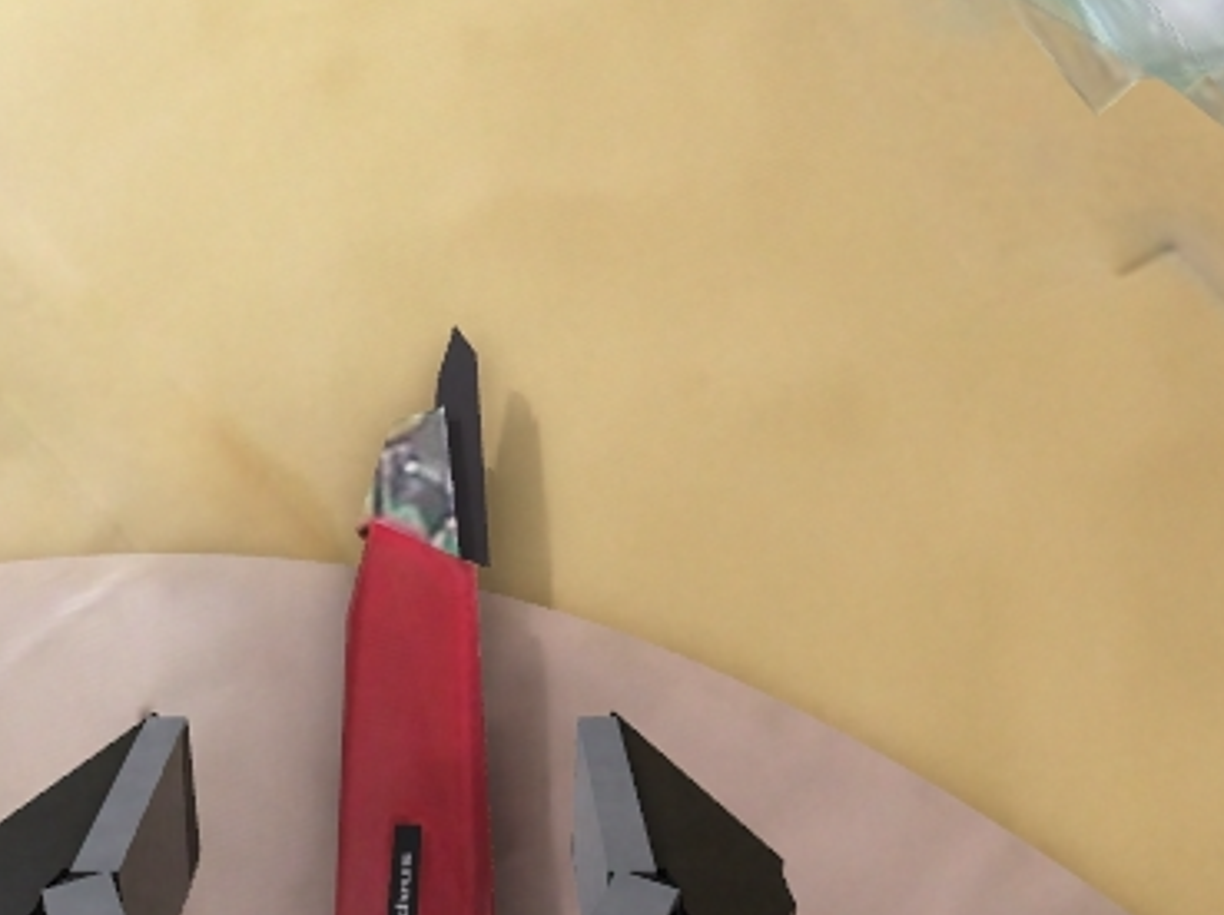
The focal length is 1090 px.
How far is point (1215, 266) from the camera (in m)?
0.28
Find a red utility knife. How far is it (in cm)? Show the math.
Location: (412, 737)
Edge pixels: (341, 710), (483, 716)
Apparent span = √((483 − 341)² + (716 − 710)²) = 142 px
Real span ≈ 3.0 cm
Depth = focal length × real span ÷ apparent span = 1090 × 3.0 ÷ 142 = 23.0 cm
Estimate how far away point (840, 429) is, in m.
0.27
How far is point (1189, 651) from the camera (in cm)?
24.8
